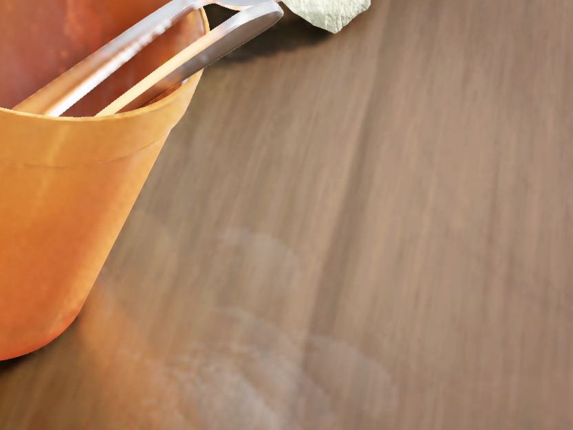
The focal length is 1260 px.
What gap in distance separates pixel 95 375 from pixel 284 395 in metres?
0.045

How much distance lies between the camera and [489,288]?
0.335 meters

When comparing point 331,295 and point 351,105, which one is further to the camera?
point 351,105

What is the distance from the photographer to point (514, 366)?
0.318 meters

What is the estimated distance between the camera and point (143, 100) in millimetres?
250

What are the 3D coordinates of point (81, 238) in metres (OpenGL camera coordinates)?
(-0.043, -0.005, -0.267)

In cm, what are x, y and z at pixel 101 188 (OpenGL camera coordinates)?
(-3.7, 0.5, -25.5)

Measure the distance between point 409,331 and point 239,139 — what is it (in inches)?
3.15

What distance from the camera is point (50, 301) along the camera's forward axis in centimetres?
28.2

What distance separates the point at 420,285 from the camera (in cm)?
33.3

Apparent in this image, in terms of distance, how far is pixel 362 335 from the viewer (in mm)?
319

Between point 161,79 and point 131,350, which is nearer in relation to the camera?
point 161,79

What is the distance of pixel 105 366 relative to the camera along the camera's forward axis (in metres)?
0.303

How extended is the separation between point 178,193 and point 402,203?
0.063 m

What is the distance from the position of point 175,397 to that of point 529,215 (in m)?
0.118

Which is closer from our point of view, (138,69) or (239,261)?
(138,69)

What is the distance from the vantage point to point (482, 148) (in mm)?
373

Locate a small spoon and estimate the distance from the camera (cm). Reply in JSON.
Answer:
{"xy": [255, 17], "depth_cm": 21.5}
